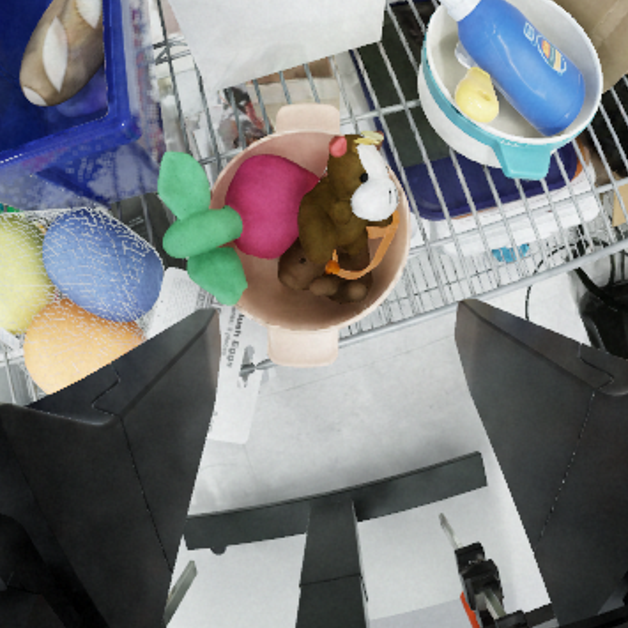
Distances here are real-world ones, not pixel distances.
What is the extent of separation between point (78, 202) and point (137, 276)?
85 mm

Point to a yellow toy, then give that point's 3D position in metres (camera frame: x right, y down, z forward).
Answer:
[474, 105], at (0.091, -0.113, 0.253)

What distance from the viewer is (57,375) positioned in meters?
0.274

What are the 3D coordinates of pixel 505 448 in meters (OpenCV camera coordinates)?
(0.036, 0.027, 0.090)

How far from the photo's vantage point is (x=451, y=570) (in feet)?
3.336

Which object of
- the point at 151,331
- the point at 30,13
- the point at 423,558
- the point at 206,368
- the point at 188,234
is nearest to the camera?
the point at 206,368

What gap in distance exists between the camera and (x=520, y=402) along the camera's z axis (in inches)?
3.28

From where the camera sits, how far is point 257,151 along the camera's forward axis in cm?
28.9

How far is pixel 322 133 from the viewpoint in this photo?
0.921 ft

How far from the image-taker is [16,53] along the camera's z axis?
0.978 ft

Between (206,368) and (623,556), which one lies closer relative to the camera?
(623,556)

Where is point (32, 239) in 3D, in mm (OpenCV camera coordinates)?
(-187, -43, 297)

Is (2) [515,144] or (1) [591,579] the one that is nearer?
(1) [591,579]

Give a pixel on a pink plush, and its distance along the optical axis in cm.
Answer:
(260, 209), 27.4 cm

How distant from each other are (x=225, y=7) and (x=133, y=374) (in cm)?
25.4

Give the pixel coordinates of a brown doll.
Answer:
(351, 158)

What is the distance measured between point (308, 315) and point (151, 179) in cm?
13.4

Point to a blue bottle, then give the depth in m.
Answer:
[506, 30], 0.257 m

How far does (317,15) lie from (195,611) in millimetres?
1198

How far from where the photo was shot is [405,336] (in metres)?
1.054

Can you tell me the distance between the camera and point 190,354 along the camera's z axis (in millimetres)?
87
